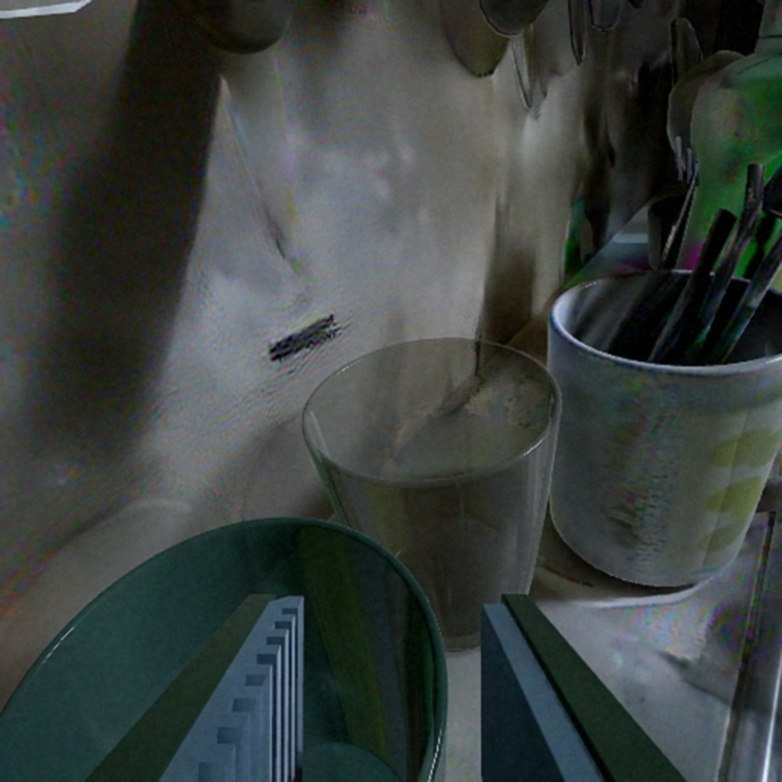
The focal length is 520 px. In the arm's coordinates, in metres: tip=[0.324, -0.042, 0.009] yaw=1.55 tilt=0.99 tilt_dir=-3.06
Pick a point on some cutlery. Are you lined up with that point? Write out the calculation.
Cutlery: pixel (775, 264)
Where the gripper would land if lowered vertically: below the image
Gap right in the image ≈ 0.126 m
Gap up in the image ≈ 0.132 m
Image right, in the arm's axes = (cos(yaw), sin(yaw)) = (cos(1.55), sin(1.55)) = (0.021, 1.000)
Image up, in the arm's axes = (-sin(yaw), cos(yaw)) = (-1.000, 0.021)
Move = gap right × image right + gap up × image up = 0.126 × (0.021, 1.000) + 0.132 × (-1.000, 0.021) = (-0.129, 0.129) m
Target = tip + move = (0.324, -0.042) + (-0.129, 0.129) = (0.195, 0.087) m
Distance to move = √((-0.129)² + 0.129²) = 0.182 m
Lined up (within 0.02 m)? 0.182 ≥ 0.02, so no
